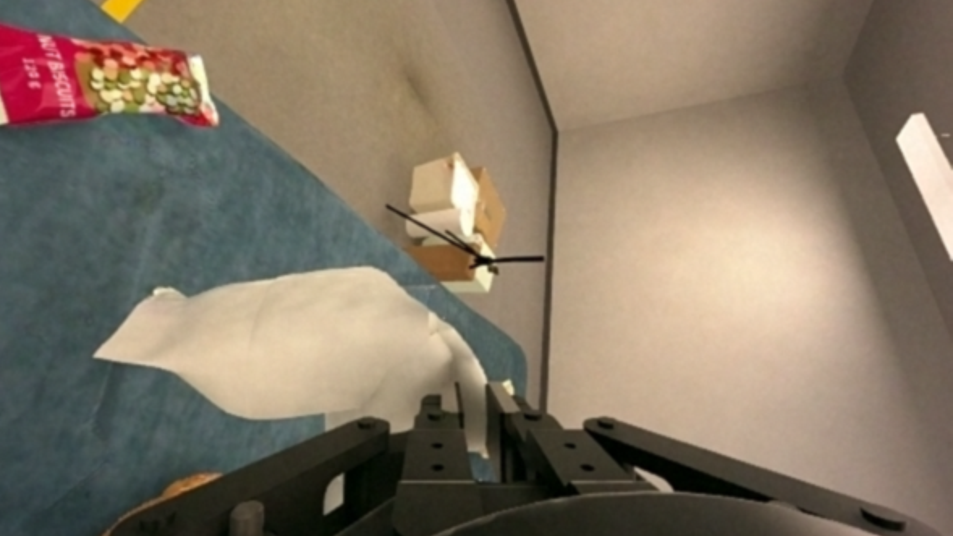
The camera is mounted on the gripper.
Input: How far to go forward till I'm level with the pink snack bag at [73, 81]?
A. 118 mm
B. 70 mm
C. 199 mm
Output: A.
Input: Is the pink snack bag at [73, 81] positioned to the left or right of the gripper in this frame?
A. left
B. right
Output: A.
